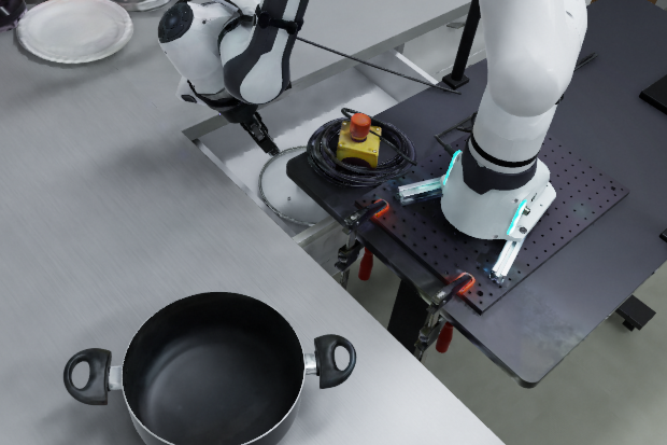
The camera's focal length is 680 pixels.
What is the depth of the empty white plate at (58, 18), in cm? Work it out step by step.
Physical span ≈ 23.6 cm
Opposite edges: (16, 31), (133, 31)
Apparent span = 133 - 16 = 117 px
Distance = focal length · physical span / apparent span = 680 · 23.6 / 117 = 137.2 cm
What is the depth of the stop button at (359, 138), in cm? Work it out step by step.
Physical span ≈ 9.2 cm
Opposite edges: (355, 165), (363, 114)
Apparent span = √((363 - 355)² + (165 - 114)²) = 52 px
Distance = focal length · physical span / apparent span = 680 · 9.2 / 52 = 120.3 cm
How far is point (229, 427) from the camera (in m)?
0.972
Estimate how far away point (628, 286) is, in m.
1.183
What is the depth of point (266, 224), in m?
1.215
